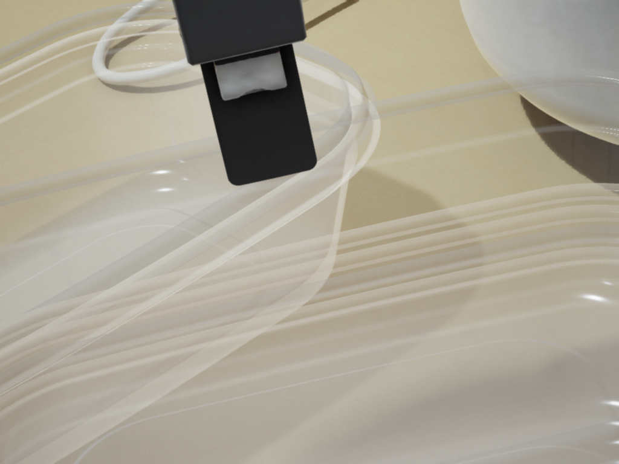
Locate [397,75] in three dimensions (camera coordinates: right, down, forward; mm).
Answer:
(30, -54, 822)

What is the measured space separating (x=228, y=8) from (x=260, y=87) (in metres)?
0.04

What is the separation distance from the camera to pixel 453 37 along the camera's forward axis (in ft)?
2.75

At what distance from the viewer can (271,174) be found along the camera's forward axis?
1.865 ft

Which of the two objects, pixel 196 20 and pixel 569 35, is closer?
pixel 196 20

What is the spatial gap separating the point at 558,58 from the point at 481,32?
0.05 metres

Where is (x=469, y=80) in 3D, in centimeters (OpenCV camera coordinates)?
(5.4, -5.2, 80.9)

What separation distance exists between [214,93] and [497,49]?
0.20 m

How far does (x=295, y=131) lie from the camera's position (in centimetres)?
56.4

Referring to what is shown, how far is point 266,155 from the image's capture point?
22.28 inches

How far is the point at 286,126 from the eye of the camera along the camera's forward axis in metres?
0.56

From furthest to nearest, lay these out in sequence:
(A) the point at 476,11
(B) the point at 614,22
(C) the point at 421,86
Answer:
(C) the point at 421,86 → (A) the point at 476,11 → (B) the point at 614,22

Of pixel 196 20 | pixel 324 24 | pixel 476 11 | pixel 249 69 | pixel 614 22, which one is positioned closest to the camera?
pixel 196 20

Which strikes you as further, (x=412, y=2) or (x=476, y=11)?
(x=412, y=2)

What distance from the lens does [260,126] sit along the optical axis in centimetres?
56.2

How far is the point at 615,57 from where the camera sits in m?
0.68

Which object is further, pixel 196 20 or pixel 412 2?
pixel 412 2

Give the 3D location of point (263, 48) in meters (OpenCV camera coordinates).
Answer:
(-0.010, -0.040, 0.527)

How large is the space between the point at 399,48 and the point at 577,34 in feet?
0.52

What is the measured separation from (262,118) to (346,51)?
0.29 meters

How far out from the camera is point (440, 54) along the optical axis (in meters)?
0.83

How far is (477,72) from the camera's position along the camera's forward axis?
2.667 feet

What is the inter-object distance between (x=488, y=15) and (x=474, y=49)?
9.9 centimetres
